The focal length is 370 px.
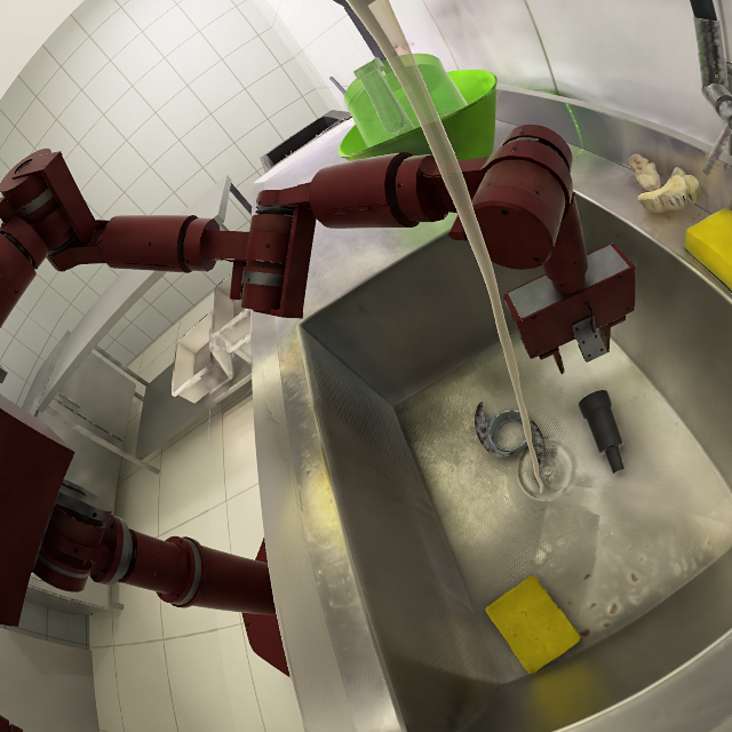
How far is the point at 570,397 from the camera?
493 millimetres

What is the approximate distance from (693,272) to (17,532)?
80.1cm

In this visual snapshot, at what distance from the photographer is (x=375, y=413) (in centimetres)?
55.0

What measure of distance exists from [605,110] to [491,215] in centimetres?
35.7

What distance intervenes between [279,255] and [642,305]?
17.50 inches

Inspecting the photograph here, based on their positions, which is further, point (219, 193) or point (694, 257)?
point (219, 193)

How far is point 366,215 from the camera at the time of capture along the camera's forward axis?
0.292 meters

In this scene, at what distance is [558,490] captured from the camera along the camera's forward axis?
1.445ft

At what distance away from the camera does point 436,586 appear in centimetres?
35.8

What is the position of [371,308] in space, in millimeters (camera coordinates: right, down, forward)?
(7, -80, 503)

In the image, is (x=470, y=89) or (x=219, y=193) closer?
(x=470, y=89)

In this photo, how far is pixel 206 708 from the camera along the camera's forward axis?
96.3 cm

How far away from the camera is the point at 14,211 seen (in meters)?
0.273

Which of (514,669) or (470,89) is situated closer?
(514,669)

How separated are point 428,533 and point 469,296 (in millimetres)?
342

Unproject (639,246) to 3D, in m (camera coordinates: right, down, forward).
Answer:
(0.305, -0.133, 0.314)

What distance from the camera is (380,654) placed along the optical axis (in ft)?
0.696

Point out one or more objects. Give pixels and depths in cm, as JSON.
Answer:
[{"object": "grey food processor blade", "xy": [482, 430], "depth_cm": 51.8}, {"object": "crate", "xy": [193, 378], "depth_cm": 168.5}, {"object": "long thin beige strip", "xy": [375, 13], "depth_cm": 7.8}, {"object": "cream food scrap", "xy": [678, 195], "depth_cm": 24.7}, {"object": "dark stepped cylinder", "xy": [594, 405], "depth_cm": 42.5}]
